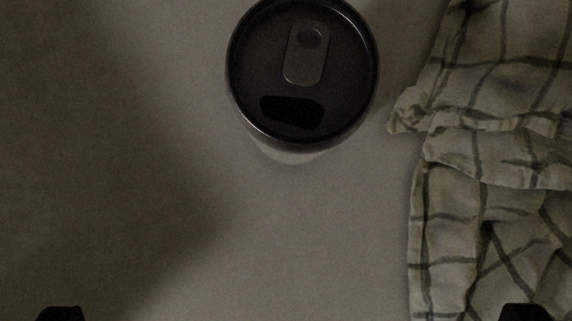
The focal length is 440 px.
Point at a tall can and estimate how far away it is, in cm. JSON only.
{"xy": [297, 43], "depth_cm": 15.2}
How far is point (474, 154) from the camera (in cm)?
28.6
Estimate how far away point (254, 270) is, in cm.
30.9
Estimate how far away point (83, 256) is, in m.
0.309
